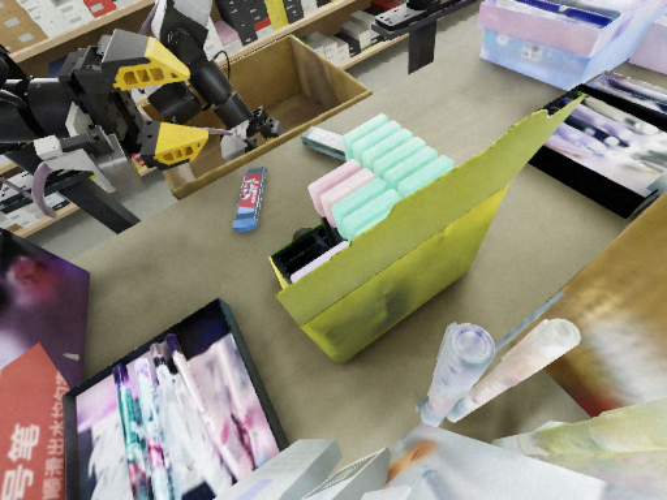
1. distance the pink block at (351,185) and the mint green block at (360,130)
about 6.3 centimeters
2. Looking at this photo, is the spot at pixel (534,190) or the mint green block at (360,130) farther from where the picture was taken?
the spot at pixel (534,190)
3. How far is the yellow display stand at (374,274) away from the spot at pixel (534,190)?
about 26.6 centimeters
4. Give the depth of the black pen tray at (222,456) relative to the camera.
about 23.8 centimeters
